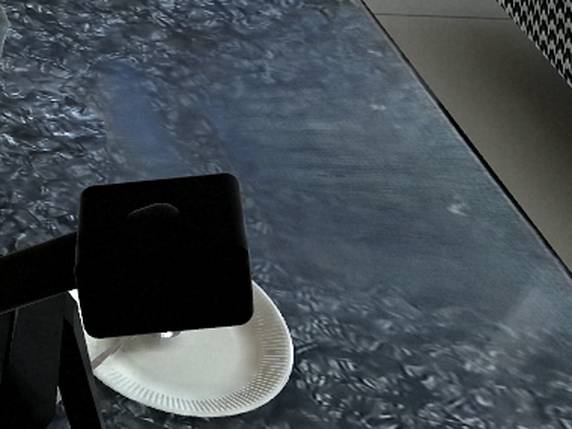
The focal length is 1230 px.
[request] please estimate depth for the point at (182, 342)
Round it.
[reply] 0.94 m
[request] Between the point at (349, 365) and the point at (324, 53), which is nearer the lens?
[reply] the point at (349, 365)
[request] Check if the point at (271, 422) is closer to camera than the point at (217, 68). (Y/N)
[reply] Y
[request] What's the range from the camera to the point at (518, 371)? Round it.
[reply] 1.05 m
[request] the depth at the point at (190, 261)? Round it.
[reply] 0.29 m
